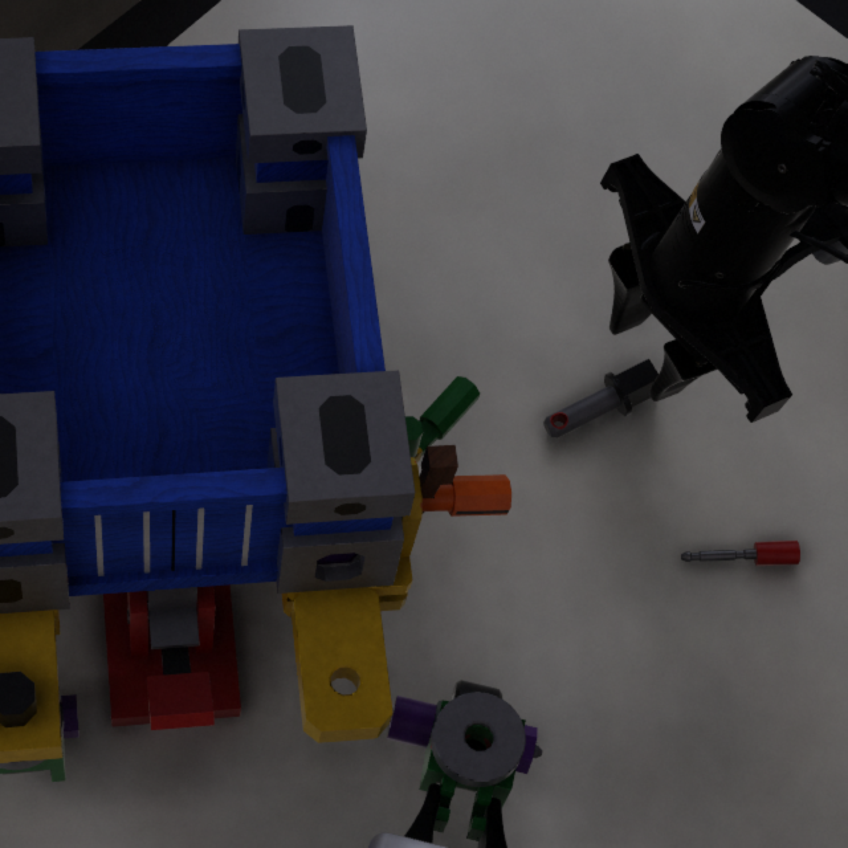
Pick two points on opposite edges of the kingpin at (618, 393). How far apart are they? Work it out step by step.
Physical span ≈ 7.0 cm
Edge pixels: (557, 438), (654, 368)
Span in pixels = sqrt((654 - 557)^2 + (438 - 368)^2) = 120 px
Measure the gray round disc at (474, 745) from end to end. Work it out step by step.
Physical span ≈ 4.9 cm
Edge pixels: (457, 781), (499, 697)
Span in pixels = sqrt((499 - 457)^2 + (781 - 697)^2) = 94 px
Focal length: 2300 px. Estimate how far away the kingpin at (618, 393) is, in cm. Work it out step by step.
Distance from the camera = focal length * physical span / span in pixels = 2300 * 7.0 / 120 = 134.2 cm
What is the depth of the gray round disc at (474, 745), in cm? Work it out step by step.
Distance from the camera = focal length * physical span / span in pixels = 2300 * 4.9 / 94 = 119.9 cm
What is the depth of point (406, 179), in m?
1.420
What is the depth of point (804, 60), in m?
1.128
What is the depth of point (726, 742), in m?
1.284
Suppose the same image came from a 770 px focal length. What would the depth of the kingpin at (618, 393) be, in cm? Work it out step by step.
Distance from the camera = focal length * physical span / span in pixels = 770 * 7.0 / 120 = 44.9 cm
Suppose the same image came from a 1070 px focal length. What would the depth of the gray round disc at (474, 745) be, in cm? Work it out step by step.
Distance from the camera = focal length * physical span / span in pixels = 1070 * 4.9 / 94 = 55.8 cm
